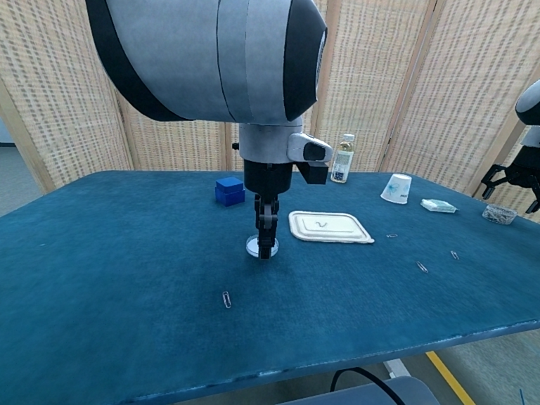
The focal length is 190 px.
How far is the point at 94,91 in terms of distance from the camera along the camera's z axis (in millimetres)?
759

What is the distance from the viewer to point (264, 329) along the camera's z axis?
0.247 meters

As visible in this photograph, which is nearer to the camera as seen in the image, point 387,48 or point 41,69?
point 41,69

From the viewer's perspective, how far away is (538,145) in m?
0.459

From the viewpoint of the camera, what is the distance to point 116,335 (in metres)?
0.230

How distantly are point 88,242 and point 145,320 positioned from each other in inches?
9.34

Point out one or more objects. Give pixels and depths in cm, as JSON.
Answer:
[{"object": "blue block", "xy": [230, 195], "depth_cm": 52.5}, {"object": "drink bottle", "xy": [338, 174], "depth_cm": 76.0}, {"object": "round container", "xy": [505, 220], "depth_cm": 53.8}, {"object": "white rectangular lid", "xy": [323, 223], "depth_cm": 47.5}]

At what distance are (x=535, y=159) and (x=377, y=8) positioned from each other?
888mm

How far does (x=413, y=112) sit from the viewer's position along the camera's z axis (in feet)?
3.423

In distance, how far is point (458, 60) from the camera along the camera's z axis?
2.784 feet

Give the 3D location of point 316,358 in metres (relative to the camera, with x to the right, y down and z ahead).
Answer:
(0.053, 0.182, 0.222)

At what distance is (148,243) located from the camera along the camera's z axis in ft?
1.241

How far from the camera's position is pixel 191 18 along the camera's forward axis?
4.82 inches

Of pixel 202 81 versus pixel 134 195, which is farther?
pixel 134 195

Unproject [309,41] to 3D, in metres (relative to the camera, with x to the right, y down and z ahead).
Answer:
(0.026, -0.107, 0.127)

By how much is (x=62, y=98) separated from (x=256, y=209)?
2.656 feet

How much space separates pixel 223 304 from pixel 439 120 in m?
1.247

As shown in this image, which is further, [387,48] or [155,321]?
[387,48]
